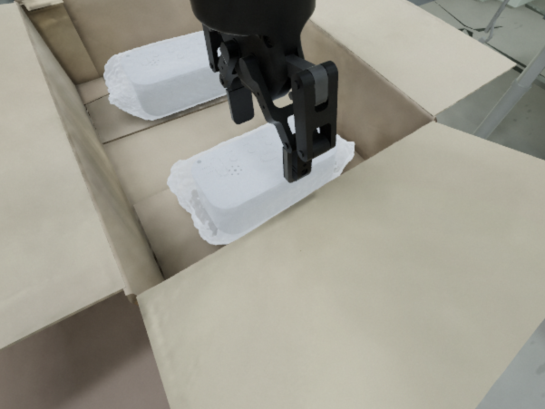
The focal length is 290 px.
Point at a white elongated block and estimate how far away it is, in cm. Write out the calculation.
Location: (144, 88)
Opposite edges: (151, 43), (173, 113)
Apparent size = sqrt((173 - 151)^2 + (113 - 43)^2) = 73 px
True size: about 8.7 cm
Depth = focal length * true size / apparent size = 290 * 8.7 / 73 = 34.6 cm
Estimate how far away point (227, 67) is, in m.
0.220
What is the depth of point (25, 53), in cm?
25.4
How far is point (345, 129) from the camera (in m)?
0.352
